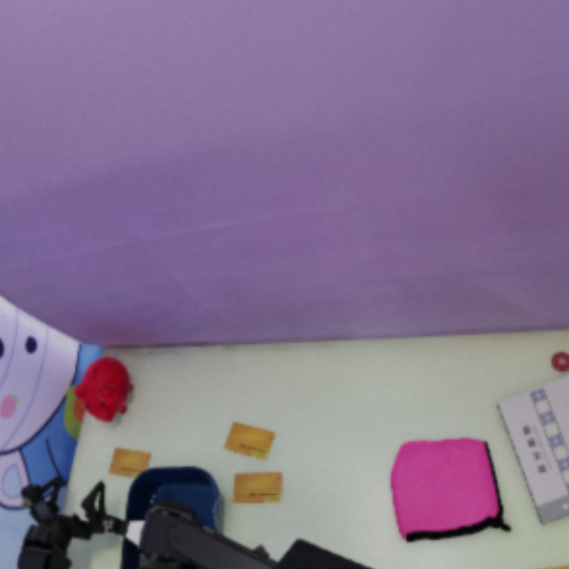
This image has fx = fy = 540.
- Set the gripper width for the pink cloth located at 444,502: how wide is it?
(a) 169 millimetres
(b) 100 millimetres
(c) 59 millimetres
- a
- Farther one, the pink cloth located at 444,502 or the red toy pig located at 113,378?
(a) the pink cloth
(b) the red toy pig
- b
